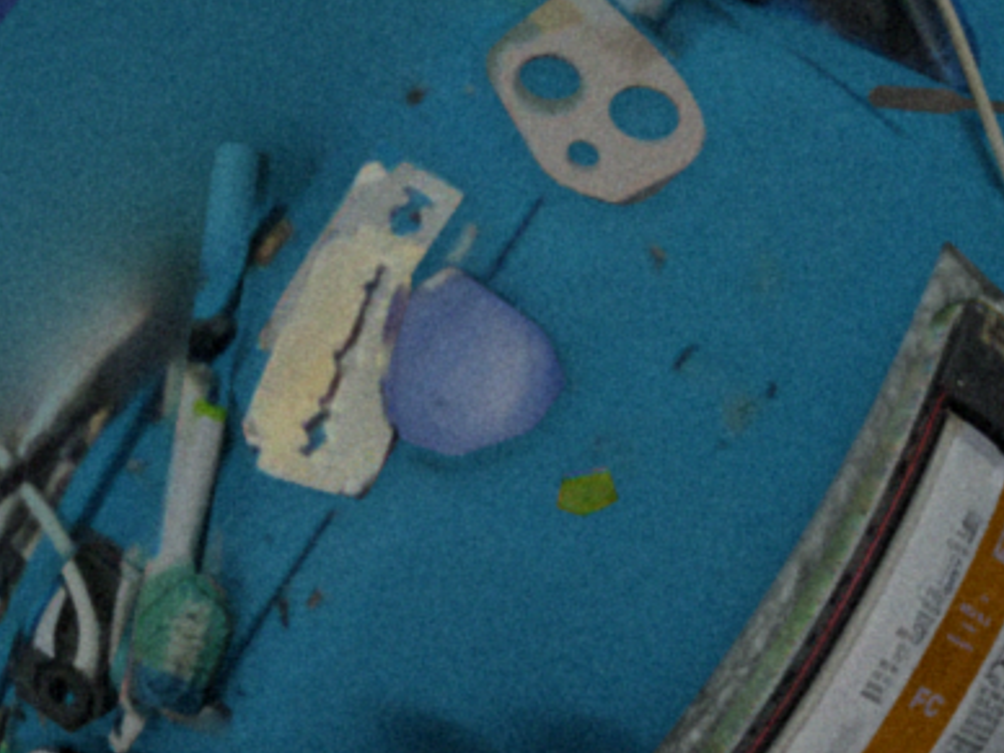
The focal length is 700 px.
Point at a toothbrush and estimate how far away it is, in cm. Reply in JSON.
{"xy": [195, 622], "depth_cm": 9.9}
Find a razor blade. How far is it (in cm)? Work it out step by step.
Location: (379, 234)
Edge pixels: (275, 478), (449, 181)
Apparent size = √((449 − 275)² + (478 − 181)²) = 344 px
Physical size ≈ 5.7 cm
Distance from the camera = focal length × physical size / apparent size = 700 × 5.7 / 344 = 11.6 cm
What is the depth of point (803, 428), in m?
0.113
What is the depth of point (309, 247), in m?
0.116
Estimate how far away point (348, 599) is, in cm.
11.0
